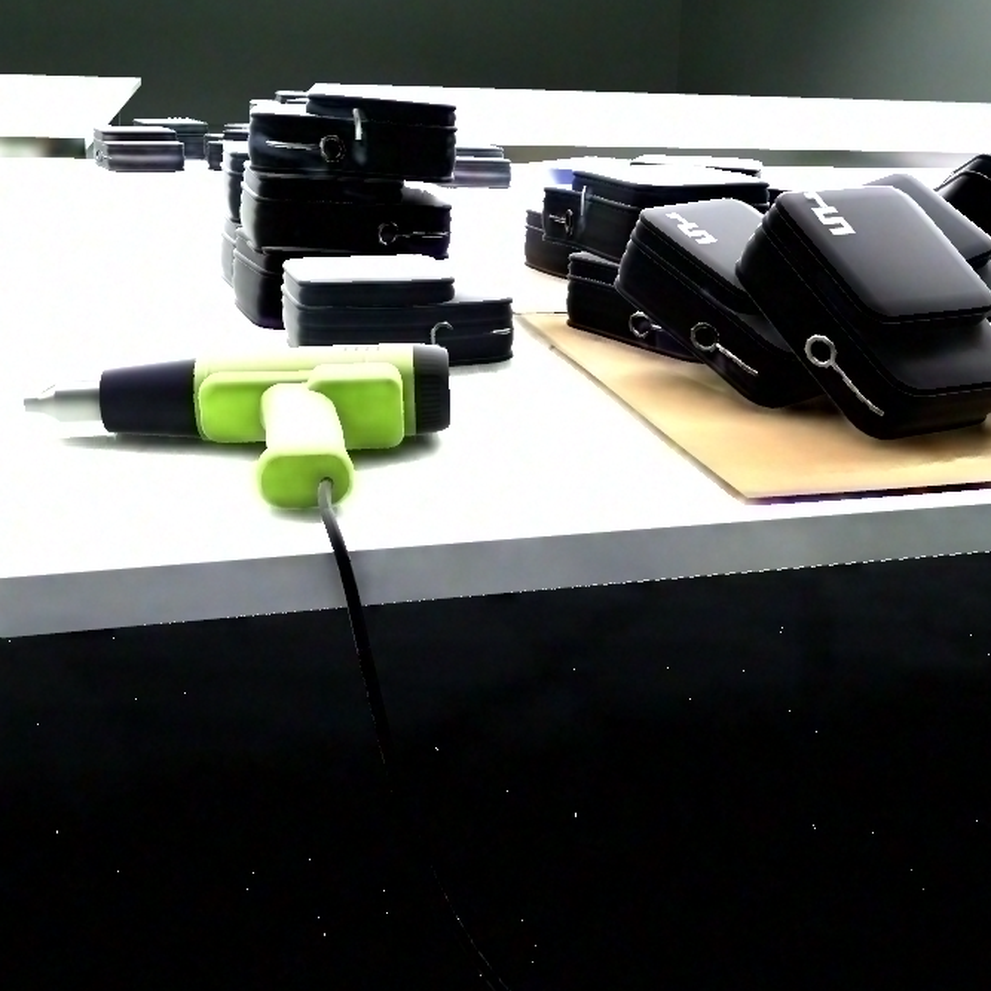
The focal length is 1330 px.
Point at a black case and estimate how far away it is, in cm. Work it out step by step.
Position in the image: (908, 317)
Opposite edges: (786, 191), (976, 425)
Size in the image = √((976 - 786)² + (425 - 191)²) = 301 px
Actual size ≈ 20.7 cm
Distance = focal length × actual size / size in the image = 1330 × 20.7 / 301 = 91.5 cm
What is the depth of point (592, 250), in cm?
115.4
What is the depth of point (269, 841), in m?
1.679
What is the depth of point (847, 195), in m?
0.945
